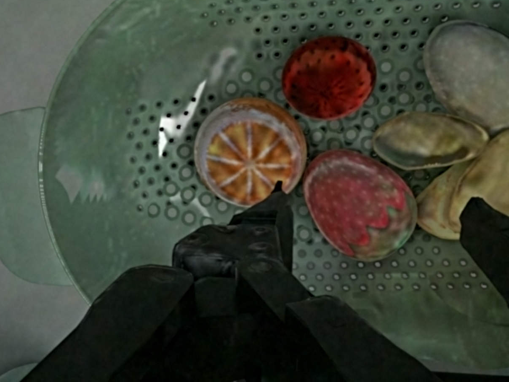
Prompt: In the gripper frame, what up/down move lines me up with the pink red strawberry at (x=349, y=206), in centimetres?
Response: 2.0 centimetres down

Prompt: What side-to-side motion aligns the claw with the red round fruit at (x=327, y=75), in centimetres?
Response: 1.3 centimetres left

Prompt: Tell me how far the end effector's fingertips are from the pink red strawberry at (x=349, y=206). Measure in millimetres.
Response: Roughly 66 millimetres

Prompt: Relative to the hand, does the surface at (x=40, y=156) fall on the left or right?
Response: Left

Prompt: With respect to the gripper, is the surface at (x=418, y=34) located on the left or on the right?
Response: Right

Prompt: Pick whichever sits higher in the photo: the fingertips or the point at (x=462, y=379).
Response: The fingertips

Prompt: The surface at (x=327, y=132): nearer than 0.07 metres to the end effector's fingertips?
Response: No

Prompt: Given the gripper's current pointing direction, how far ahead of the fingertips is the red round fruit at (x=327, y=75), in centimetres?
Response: Roughly 6.0 centimetres

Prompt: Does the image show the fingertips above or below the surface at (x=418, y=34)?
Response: Below

